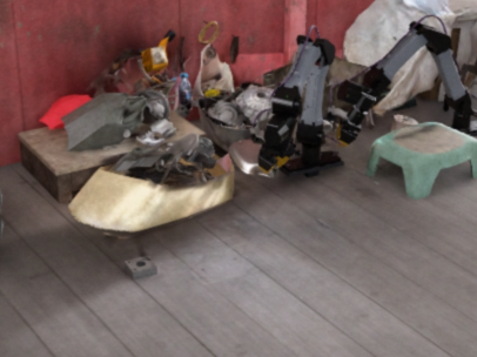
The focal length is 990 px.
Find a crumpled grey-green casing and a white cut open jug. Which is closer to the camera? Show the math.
Crumpled grey-green casing: at (89, 127), depth ~ 313.4 cm
White cut open jug: at (224, 78), depth ~ 365.6 cm
Compare the depths: 313.4 < 365.6
Answer: crumpled grey-green casing
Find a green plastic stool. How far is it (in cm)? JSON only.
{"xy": [434, 154], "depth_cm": 313.2}
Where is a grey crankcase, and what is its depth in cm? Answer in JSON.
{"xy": [149, 159], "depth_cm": 301.4}
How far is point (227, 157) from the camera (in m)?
3.105
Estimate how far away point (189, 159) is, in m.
3.055
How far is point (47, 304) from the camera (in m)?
2.564
